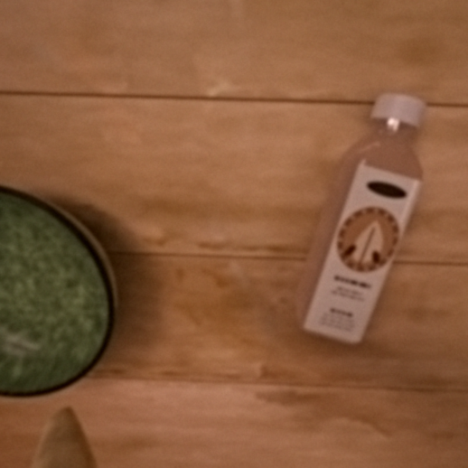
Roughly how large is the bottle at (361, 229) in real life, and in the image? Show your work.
Physical span ≈ 18.3 cm
Endpoints: (325, 337), (398, 120)
Span in the image = √((398 − 325)² + (337 − 120)²) = 229 px
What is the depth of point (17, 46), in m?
0.233
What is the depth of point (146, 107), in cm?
24.2
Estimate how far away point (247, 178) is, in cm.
25.3
